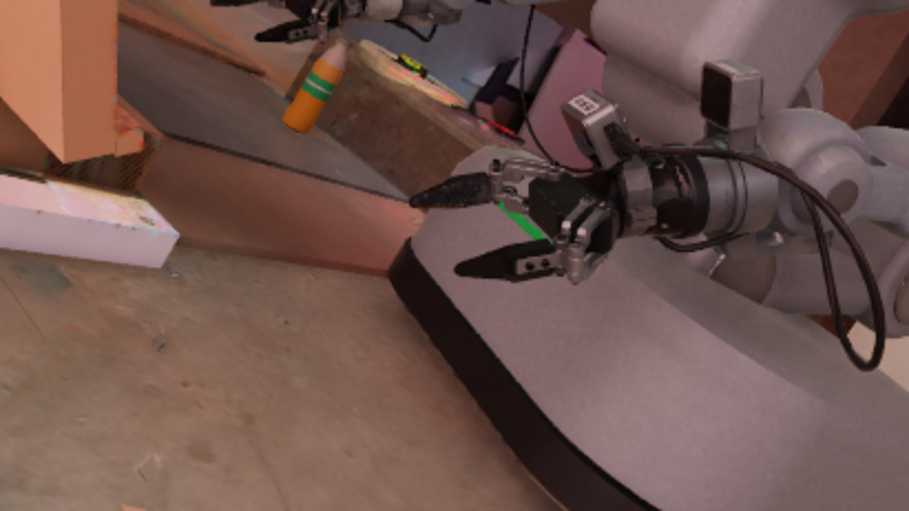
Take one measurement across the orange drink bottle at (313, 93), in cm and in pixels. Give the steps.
Real span: about 19.3 cm
Endpoints: (292, 130), (345, 40)
Apparent span = sqrt((345 - 292)^2 + (130 - 40)^2) = 104 px
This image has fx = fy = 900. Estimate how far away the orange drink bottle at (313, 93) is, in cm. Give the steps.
Distance = focal length * real span / apparent span = 900 * 19.3 / 104 = 167.0 cm
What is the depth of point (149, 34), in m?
1.726
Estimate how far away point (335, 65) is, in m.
1.654
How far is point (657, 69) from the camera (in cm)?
85.3
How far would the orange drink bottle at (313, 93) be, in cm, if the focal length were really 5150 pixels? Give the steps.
Distance = focal length * real span / apparent span = 5150 * 19.3 / 104 = 955.7 cm
